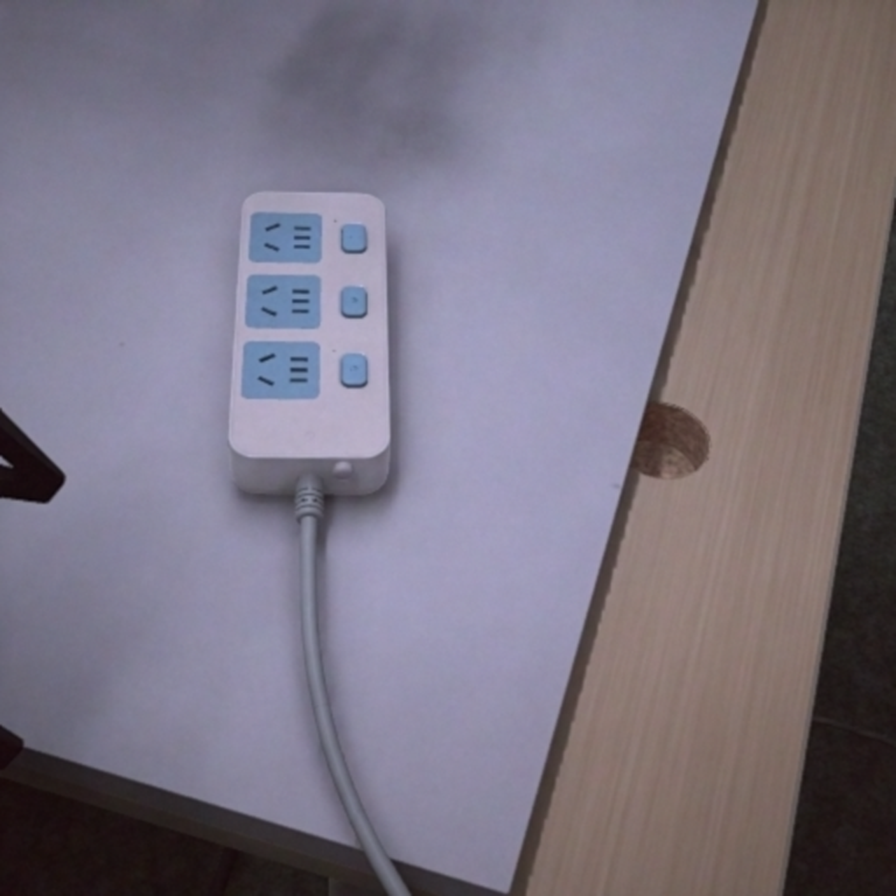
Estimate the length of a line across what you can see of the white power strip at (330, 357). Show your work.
Physical size ~ 6.9 cm
Endpoints: (233, 357), (388, 357)
Size in the image = 388 - 233 = 155 px
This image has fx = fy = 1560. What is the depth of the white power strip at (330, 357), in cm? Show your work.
Depth = focal length * physical size / size in the image = 1560 * 6.9 / 155 = 69.4 cm
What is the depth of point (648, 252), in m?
0.794
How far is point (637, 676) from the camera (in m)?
0.661
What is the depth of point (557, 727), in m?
0.643
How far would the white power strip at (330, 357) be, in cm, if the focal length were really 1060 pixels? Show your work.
Depth = focal length * physical size / size in the image = 1060 * 6.9 / 155 = 47.2 cm
